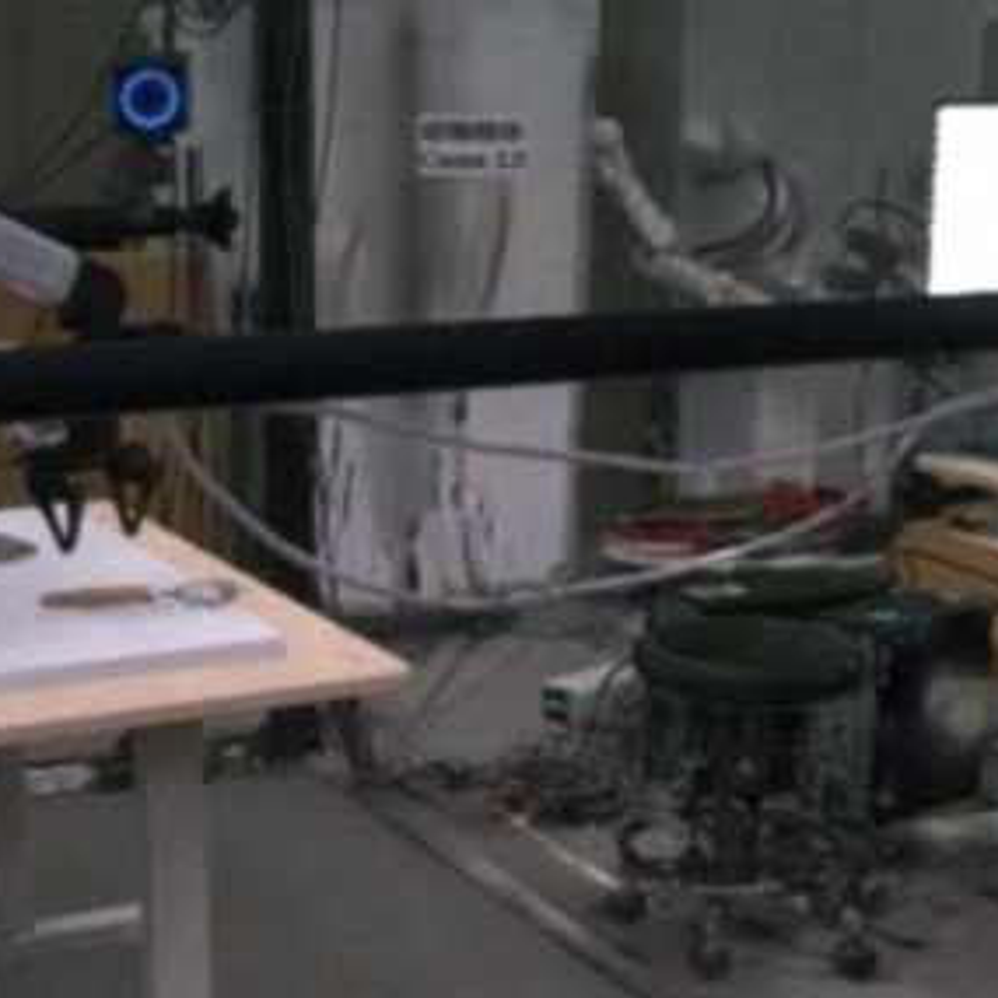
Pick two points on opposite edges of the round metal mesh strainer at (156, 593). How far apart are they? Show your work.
Physical span ~ 20.3 cm
Edges: (49, 593), (241, 593)
Span in pixels = 241 - 49 = 192 px
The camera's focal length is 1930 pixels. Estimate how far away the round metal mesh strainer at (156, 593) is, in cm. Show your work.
Depth = focal length * physical span / span in pixels = 1930 * 20.3 / 192 = 204.1 cm
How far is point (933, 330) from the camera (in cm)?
126.5
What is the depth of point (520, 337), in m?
1.145
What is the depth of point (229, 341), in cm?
108.0
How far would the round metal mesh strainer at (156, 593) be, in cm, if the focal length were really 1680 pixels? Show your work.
Depth = focal length * physical span / span in pixels = 1680 * 20.3 / 192 = 177.6 cm
